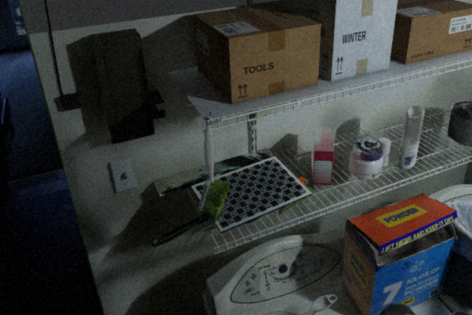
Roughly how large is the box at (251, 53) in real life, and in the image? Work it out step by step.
Real size ≈ 34.9 cm
Opposite edges: (197, 61), (319, 44)
Size in the image = √((319 - 197)² + (61 - 44)²) = 123 px
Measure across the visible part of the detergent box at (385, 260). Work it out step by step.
Real size ≈ 35.7 cm
Opposite edges: (343, 275), (456, 237)
Size in the image = √((456 - 343)² + (275 - 237)²) = 119 px
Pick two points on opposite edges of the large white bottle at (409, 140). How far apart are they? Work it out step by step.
Real size ≈ 21.5 cm
Opposite edges: (405, 169), (416, 106)
Size in the image = √((416 - 405)² + (169 - 106)²) = 64 px
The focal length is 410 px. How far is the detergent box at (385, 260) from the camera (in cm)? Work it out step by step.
Distance from the camera = focal length × real size / size in the image = 410 × 35.7 / 119 = 123.0 cm
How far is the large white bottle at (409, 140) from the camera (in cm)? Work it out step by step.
Distance from the camera = focal length × real size / size in the image = 410 × 21.5 / 64 = 137.7 cm
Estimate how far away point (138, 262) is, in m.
1.459
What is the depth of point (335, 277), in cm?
137.6
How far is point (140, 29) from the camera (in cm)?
114.0
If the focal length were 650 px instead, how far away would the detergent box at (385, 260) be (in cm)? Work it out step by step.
Distance from the camera = focal length × real size / size in the image = 650 × 35.7 / 119 = 195.0 cm
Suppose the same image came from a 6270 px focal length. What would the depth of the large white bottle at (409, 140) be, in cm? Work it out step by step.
Distance from the camera = focal length × real size / size in the image = 6270 × 21.5 / 64 = 2106.3 cm
